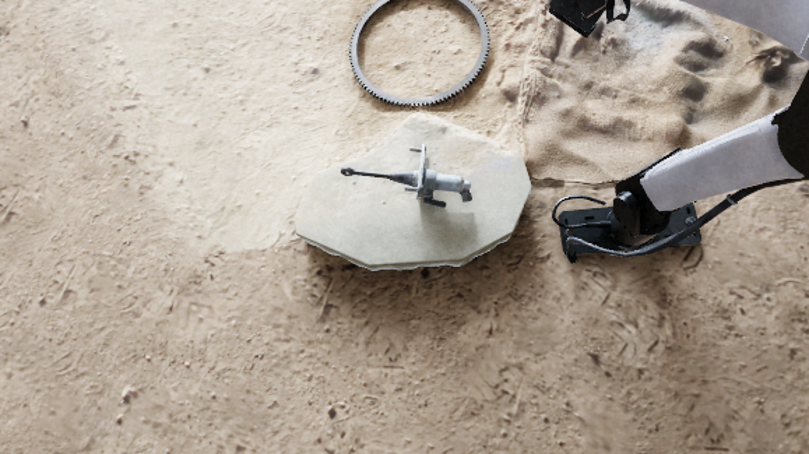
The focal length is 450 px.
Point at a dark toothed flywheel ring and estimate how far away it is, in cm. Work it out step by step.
Position in the image: (370, 16)
Edges: (349, 46), (489, 46)
Size in pixels = 489 − 349 = 140 px
Physical size ≈ 24.8 cm
Depth = focal length × physical size / size in pixels = 450 × 24.8 / 140 = 79.7 cm
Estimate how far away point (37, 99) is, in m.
0.858
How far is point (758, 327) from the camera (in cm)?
64.9
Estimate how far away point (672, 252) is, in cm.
67.9
